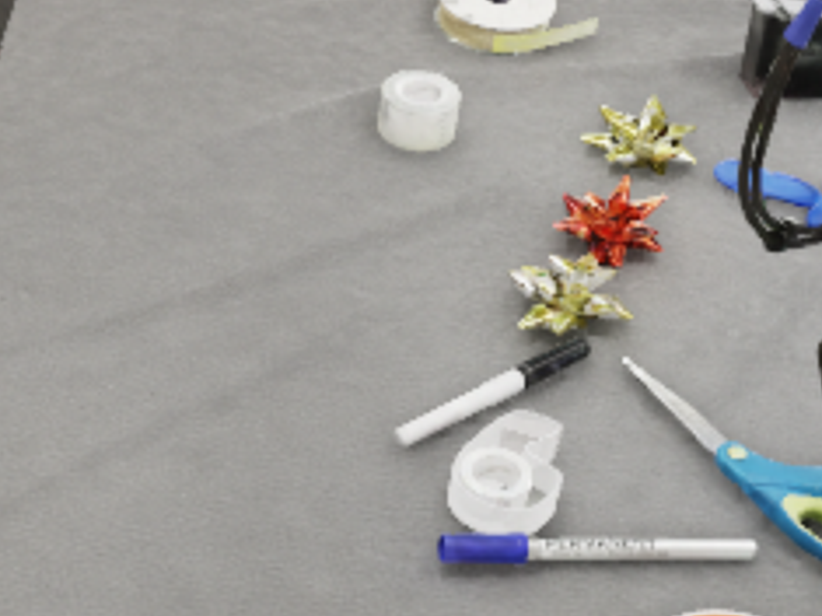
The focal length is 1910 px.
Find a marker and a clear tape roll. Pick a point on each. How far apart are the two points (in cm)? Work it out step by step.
Marker: pixel (732, 551), depth ~ 97.9 cm
Clear tape roll: pixel (498, 495), depth ~ 97.7 cm
Gap in the image plane ~ 12.3 cm
Depth gap = 97.9 - 97.7 = 0.2 cm
Distance = sqrt(gap in the image plane**2 + depth gap**2) = sqrt(12.3**2 + 0.2**2) = 12.3 cm
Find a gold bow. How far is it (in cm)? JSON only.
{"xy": [564, 295], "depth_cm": 111.4}
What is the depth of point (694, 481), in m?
1.028
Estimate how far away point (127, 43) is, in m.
1.289
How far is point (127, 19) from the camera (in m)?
1.311
